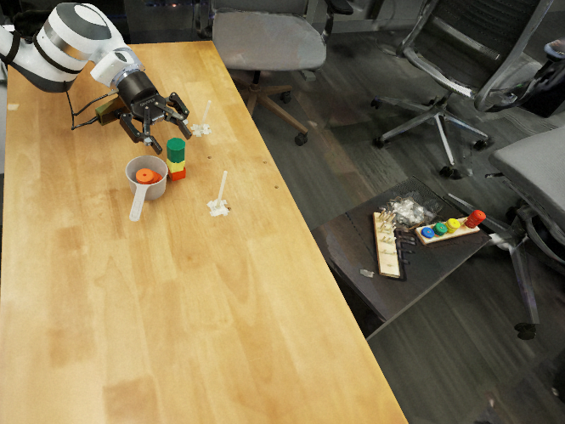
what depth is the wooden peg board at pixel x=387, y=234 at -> 1185 millimetres
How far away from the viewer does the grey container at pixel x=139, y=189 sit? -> 722 millimetres
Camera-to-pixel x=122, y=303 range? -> 634 millimetres
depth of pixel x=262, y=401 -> 596 millimetres
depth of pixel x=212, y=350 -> 625 millimetres
